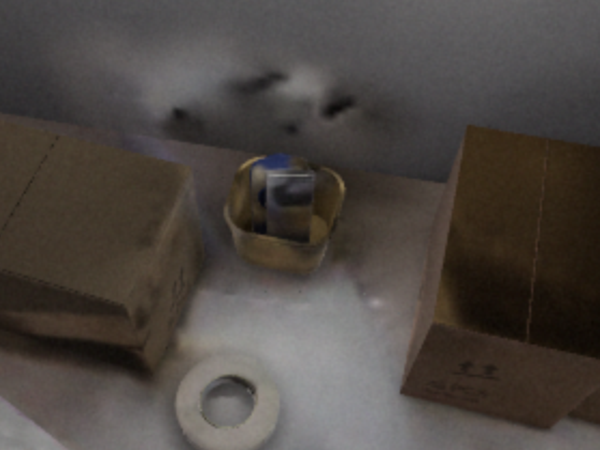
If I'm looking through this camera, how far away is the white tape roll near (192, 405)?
96.1cm.
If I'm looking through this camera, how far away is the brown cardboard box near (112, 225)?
90.2cm.
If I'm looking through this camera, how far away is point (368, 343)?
106.8cm.
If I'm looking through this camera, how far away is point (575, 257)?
88.9cm.
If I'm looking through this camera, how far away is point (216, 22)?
108.3cm.
